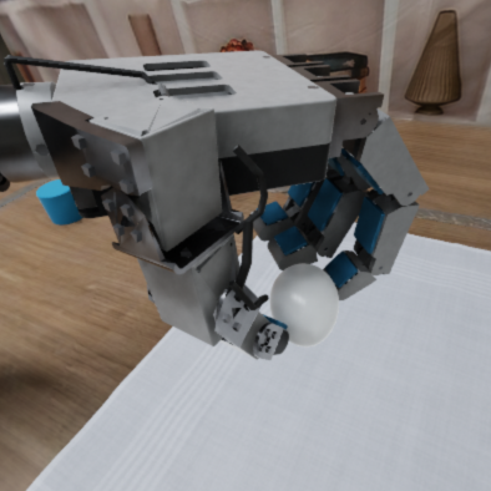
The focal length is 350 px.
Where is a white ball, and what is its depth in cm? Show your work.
Location: (315, 317)
Edges: (282, 271), (328, 334)
Size in the image = sqrt((328 - 282)^2 + (334 - 271)^2) = 78 px
Physical size: about 5.0 cm
Distance from the camera = focal length * physical size / size in the image = 350 * 5.0 / 78 = 22.4 cm
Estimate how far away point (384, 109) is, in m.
0.588
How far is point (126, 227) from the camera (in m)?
0.116
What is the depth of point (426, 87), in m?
0.540
